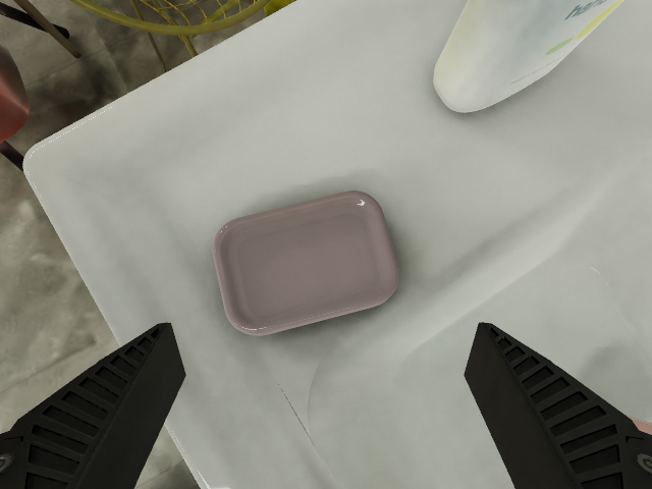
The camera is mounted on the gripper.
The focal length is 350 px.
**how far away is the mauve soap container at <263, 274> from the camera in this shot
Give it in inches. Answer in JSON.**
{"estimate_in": 7.5}

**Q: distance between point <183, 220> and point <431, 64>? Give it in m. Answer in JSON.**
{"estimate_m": 0.203}

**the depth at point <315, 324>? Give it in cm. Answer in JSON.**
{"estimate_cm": 22.2}

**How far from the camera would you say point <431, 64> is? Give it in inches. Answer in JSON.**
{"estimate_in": 9.7}

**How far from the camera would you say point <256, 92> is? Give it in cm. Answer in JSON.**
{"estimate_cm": 23.1}

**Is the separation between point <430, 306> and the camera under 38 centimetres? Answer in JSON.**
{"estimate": true}

